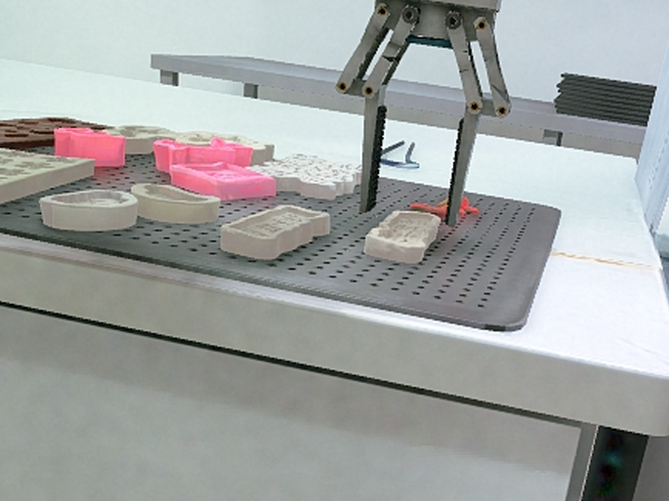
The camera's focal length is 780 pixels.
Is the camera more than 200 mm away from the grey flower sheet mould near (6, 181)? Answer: yes
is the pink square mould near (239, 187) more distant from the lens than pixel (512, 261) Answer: yes
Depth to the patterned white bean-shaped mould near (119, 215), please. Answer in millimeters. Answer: 520 mm
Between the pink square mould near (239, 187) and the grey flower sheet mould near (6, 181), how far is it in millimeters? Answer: 169 mm
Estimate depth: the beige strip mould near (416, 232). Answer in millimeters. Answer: 566 mm
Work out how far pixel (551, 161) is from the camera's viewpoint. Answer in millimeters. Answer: 1161 mm
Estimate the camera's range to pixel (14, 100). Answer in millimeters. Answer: 1087 mm
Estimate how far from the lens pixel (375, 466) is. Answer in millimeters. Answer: 491 mm
